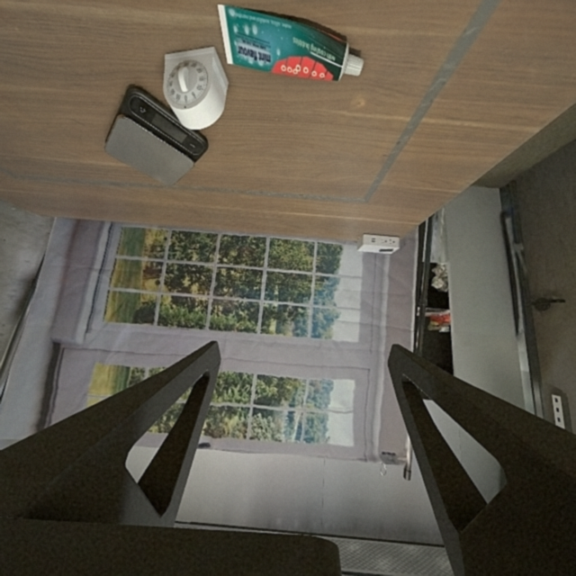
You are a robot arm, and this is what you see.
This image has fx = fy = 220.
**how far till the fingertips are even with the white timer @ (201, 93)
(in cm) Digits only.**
30.3

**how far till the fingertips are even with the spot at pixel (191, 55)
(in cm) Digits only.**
33.4

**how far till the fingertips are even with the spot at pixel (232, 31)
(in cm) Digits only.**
31.8

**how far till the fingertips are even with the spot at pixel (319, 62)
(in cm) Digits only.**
30.5

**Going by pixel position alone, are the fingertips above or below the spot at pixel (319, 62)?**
below

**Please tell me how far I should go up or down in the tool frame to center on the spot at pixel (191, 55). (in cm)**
up by 23.5

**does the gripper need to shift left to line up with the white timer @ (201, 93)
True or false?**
true

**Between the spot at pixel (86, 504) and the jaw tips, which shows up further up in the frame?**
the jaw tips

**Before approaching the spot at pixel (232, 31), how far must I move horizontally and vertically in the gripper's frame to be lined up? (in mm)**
left by 94, up by 250

